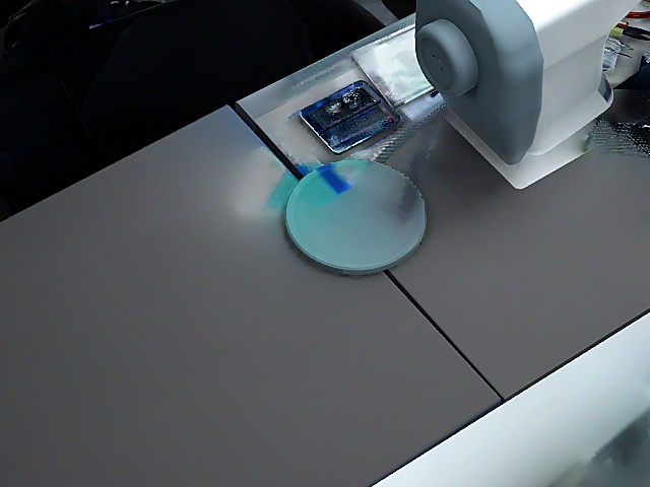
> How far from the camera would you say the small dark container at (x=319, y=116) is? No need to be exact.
I'd say 1.7 m.
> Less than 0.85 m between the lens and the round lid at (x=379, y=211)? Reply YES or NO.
NO
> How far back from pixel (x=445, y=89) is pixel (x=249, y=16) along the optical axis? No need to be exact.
Pixel (x=249, y=16) is farther by 0.6 m.
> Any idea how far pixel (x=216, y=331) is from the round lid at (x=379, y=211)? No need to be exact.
Roughly 0.2 m in a straight line.
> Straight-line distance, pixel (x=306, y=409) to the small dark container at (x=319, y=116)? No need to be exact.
It comes to 0.4 m.
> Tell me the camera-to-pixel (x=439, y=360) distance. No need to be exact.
Roughly 1.5 m from the viewpoint.
